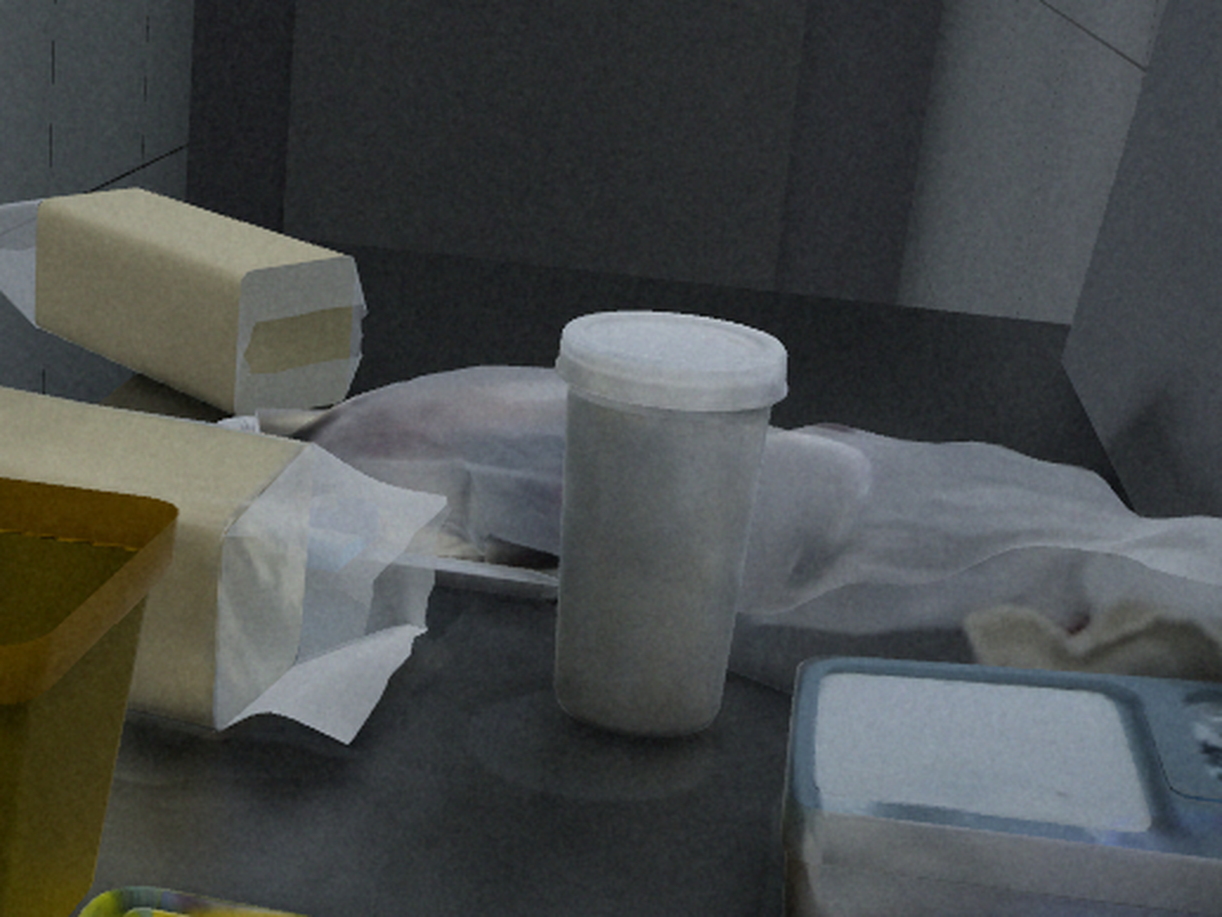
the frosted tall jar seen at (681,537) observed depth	72.9 cm.
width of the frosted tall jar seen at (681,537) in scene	6.5 cm.
